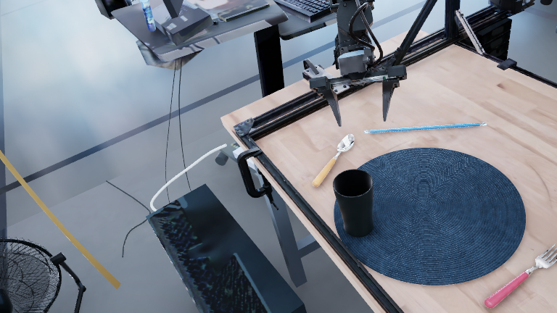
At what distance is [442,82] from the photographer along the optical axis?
4.236ft

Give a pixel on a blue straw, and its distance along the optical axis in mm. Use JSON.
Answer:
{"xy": [372, 130], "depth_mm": 1181}

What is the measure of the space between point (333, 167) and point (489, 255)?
0.401 m

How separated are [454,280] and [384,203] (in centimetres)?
22.6

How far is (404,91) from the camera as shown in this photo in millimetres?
1294

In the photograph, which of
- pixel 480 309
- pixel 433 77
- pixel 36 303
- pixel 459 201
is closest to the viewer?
pixel 480 309

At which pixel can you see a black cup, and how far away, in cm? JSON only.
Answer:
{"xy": [353, 209], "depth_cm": 87.1}

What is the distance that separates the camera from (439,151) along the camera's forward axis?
1.078 m

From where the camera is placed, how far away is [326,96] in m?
0.877

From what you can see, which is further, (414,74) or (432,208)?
(414,74)

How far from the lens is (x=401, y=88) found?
4.299 ft

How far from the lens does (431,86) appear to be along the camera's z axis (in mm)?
1286

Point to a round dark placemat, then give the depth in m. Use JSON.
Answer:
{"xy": [425, 223], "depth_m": 0.929}

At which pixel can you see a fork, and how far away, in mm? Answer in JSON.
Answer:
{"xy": [497, 300], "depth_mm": 768}

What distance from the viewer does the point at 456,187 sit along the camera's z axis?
0.985m

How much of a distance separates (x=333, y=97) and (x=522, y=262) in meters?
0.453

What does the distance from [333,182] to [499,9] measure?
1.034 metres

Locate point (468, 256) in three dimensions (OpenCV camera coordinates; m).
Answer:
(0.353, 0.185, 0.852)

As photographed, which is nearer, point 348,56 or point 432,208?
point 348,56

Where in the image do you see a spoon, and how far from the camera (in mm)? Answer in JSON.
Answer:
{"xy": [349, 139], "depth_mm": 1169}

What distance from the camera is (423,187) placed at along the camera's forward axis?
1004 millimetres

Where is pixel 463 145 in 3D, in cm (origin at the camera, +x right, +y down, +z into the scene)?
(43.6, -2.6, 108.2)
